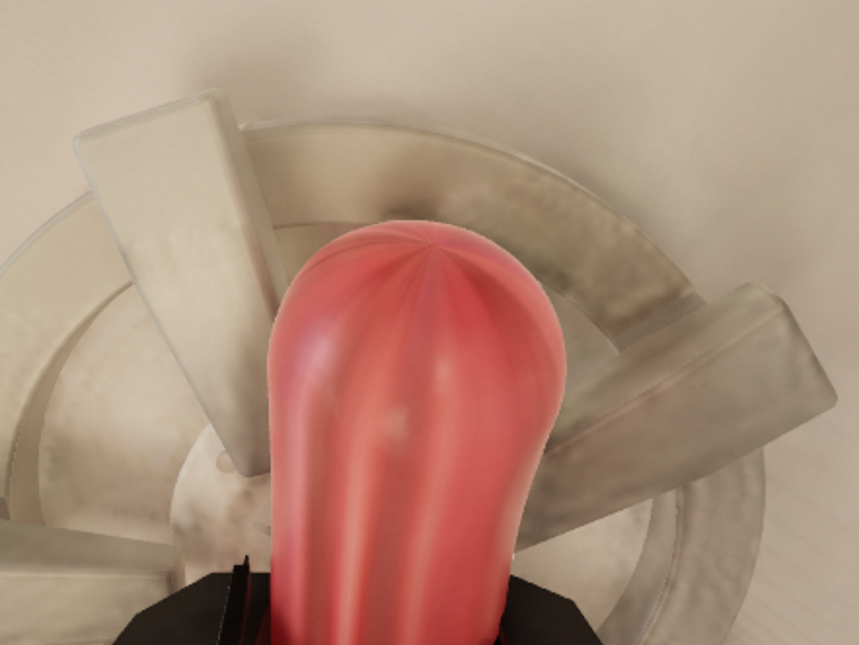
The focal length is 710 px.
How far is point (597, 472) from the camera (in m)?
0.089
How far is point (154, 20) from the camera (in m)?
0.097
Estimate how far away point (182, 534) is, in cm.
10.9
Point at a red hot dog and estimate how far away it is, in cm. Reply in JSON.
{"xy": [425, 458], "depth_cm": 5.5}
